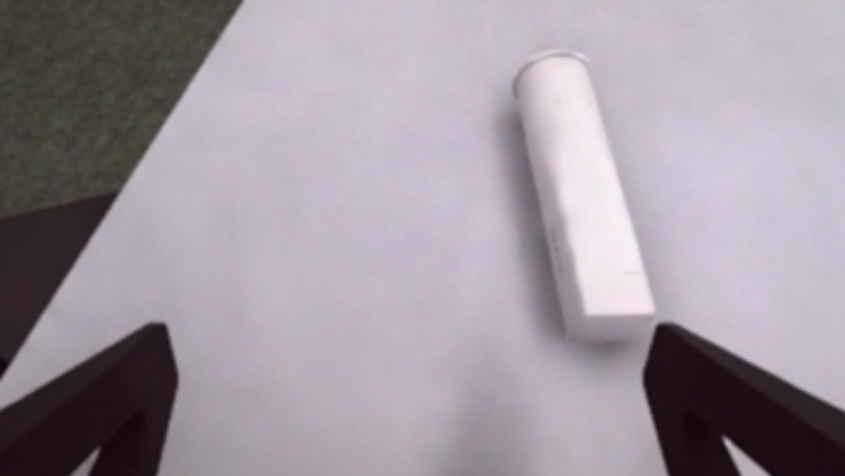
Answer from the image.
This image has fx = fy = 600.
Q1. Is the gap between the fingertips and the white tapered container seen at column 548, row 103 smaller than 2 in?
A1. No

Q2. How far ahead of the fingertips, along the approach axis, is pixel column 460, row 160? Use a full sentence.
A2. The forward distance from the fingertips along the gripper's pointing direction to pixel column 460, row 160 is 3.8 in.

Q3. Side offset from my fingertips to pixel column 562, row 310? Use a full sentence.
A3. To line the gripper up with pixel column 562, row 310, it needs to move 1.7 in right.

